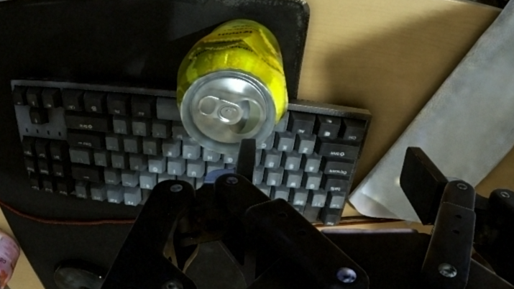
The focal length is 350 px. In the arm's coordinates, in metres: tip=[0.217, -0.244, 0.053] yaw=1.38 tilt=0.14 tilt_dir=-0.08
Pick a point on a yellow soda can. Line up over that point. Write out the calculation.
Yellow soda can: at (241, 68)
Going straight down, the gripper lands at: (303, 56)
Offset right in the image ~ -0.046 m
Offset up in the image ~ 0.030 m (measured in the arm's xy plane; from this camera angle, the point appears below the landing spot)
Image right, in the arm's axes = (cos(yaw), sin(yaw)) = (cos(1.38), sin(1.38)) = (0.190, 0.982)
Image up, in the arm's axes = (-sin(yaw), cos(yaw)) = (-0.982, 0.190)
Move = offset right * image right + offset up * image up = -0.046 * (0.190, 0.982) + 0.030 * (-0.982, 0.190) = (-0.038, -0.039) m
New position = tip + move = (0.217, -0.244) + (-0.038, -0.039) = (0.179, -0.283) m
Distance to move = sqrt((-0.038)**2 + (-0.039)**2) = 0.054 m
Lined up before the move (within 0.02 m)? 0.054 >= 0.02, so no
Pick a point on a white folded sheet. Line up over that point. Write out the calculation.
White folded sheet: at (511, 51)
Going straight down, the gripper lands at: (303, 56)
Offset right in the image ~ 0.195 m
Offset up in the image ~ 0.036 m
Image right, in the arm's axes = (cos(yaw), sin(yaw)) = (cos(1.38), sin(1.38)) = (0.190, 0.982)
Image up, in the arm's axes = (-sin(yaw), cos(yaw)) = (-0.982, 0.190)
Move = offset right * image right + offset up * image up = 0.195 * (0.190, 0.982) + 0.036 * (-0.982, 0.190) = (0.002, 0.198) m
New position = tip + move = (0.217, -0.244) + (0.002, 0.198) = (0.219, -0.046) m
Distance to move = sqrt(0.002**2 + 0.198**2) = 0.198 m
Lined up before the move (within 0.02 m)? 0.198 >= 0.02, so no
